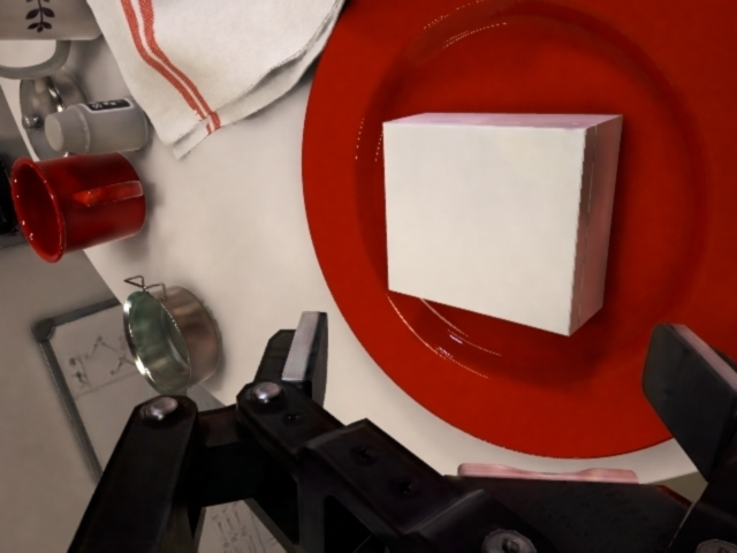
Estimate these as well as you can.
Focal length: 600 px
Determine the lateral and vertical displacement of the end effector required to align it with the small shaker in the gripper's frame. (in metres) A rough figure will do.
0.25 to the left, 0.01 up
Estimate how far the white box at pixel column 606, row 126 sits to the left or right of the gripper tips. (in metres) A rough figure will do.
0.06 to the right
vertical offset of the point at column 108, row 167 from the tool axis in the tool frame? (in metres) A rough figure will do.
0.03 down
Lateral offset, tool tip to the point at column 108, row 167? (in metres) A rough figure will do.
0.26 to the left
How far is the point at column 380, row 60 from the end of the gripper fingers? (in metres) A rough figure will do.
0.19
